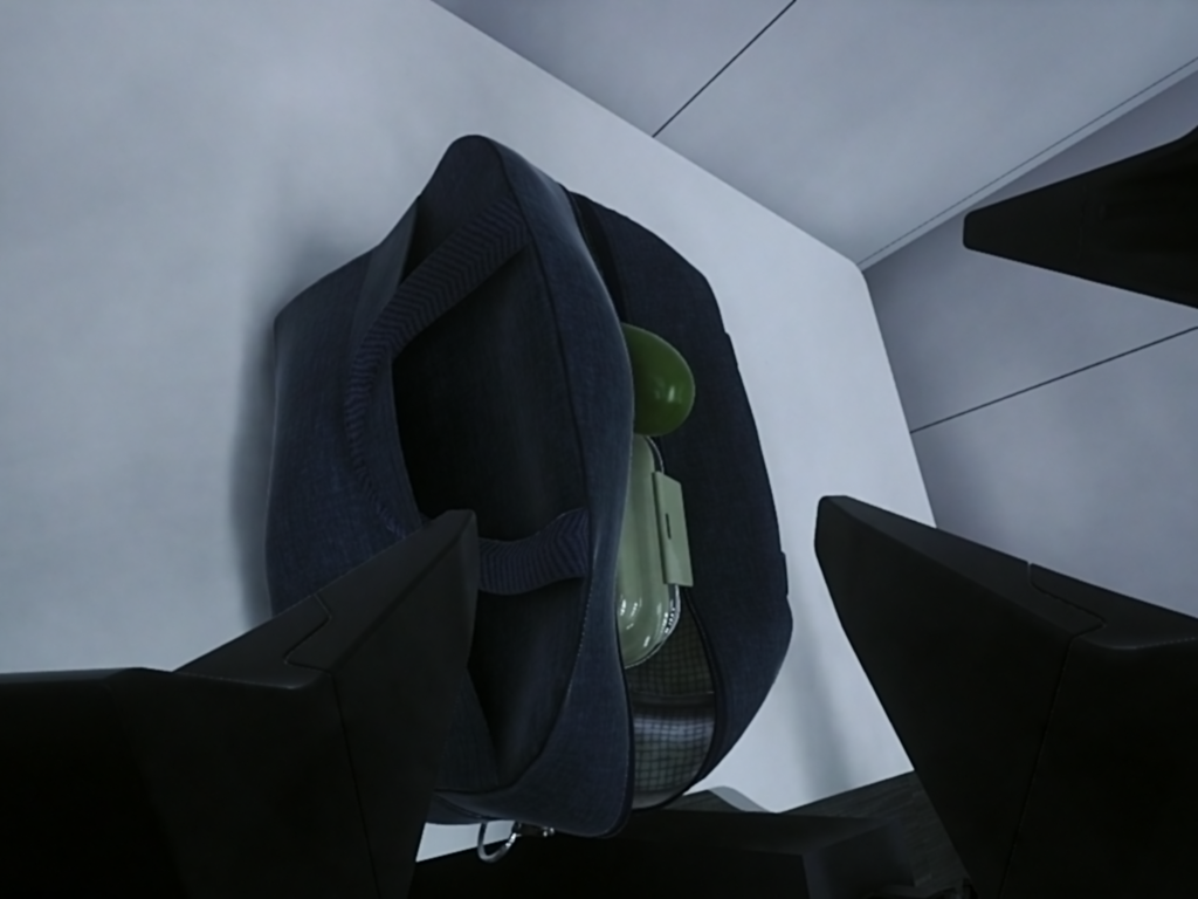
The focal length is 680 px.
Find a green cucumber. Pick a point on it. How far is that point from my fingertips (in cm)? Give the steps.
Where the fingertips would meet: pixel (647, 533), depth ≈ 11.2 cm
Green cucumber: pixel (663, 390), depth ≈ 24.6 cm
Forward = object depth − fingertip depth = 24.6 − 11.2 = 13.4 cm
Right of the fingertips ≈ 1.5 cm
Down from the fingertips ≈ -3.5 cm
Straight-line distance = √(forward² + right² + down²) = √(13.4² + 1.5² + (-3.5)²) = 13.9 cm
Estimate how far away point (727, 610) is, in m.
0.279
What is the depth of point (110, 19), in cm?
34.7
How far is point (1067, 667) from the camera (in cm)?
6.1
